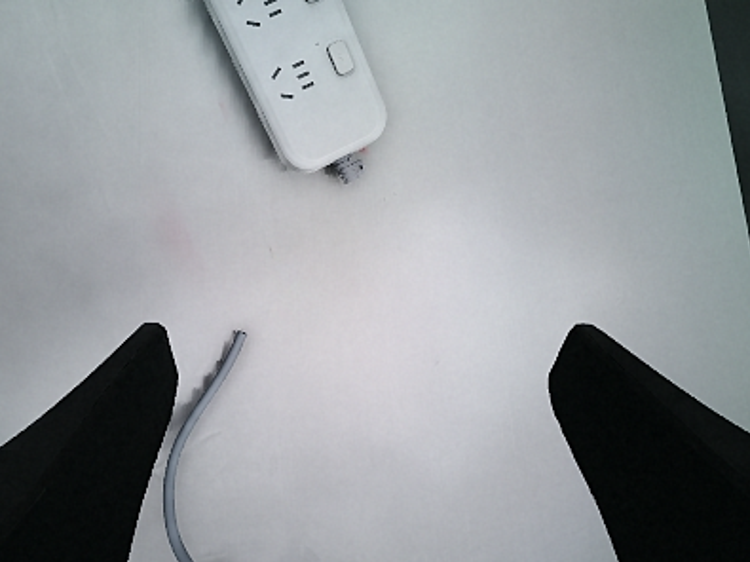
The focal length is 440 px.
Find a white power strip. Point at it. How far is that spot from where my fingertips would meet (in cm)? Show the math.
Where the fingertips would meet: pixel (366, 352), depth ~ 11.4 cm
White power strip: pixel (295, 78), depth ~ 25.8 cm
Forward = object depth - fingertip depth = 25.8 - 11.4 = 14.4 cm
Right of the fingertips ~ -3.0 cm
Down from the fingertips ~ -14.5 cm
Distance = sqrt(forward**2 + right**2 + down**2) = sqrt(14.4**2 + (-3.0)**2 + (-14.5)**2) = 20.7 cm
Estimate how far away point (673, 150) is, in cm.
35.3
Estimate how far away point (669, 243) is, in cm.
36.6
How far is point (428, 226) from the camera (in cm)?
31.8
